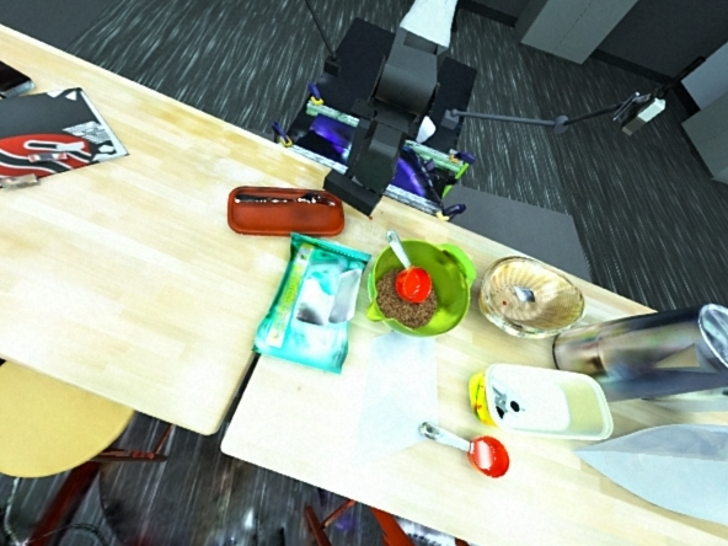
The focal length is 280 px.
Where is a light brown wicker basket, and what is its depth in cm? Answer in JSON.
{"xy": [539, 317], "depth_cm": 56.9}
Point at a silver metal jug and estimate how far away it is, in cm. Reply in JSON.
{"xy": [694, 349], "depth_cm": 39.7}
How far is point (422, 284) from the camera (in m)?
0.56
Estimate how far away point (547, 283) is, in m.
0.60
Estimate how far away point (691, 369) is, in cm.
40.1
